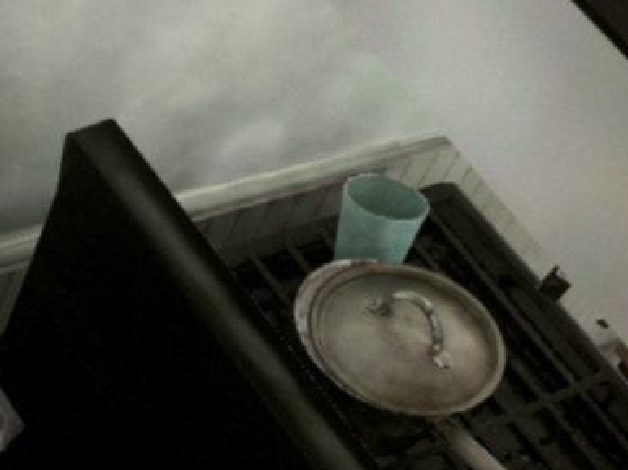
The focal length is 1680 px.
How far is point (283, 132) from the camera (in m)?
1.852
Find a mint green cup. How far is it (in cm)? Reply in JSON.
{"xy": [378, 231], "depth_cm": 168.9}
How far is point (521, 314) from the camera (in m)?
1.902
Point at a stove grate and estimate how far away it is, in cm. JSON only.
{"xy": [446, 194], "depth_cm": 195.6}
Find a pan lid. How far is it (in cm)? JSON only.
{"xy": [373, 330], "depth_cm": 161.0}
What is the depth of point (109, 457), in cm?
153.5
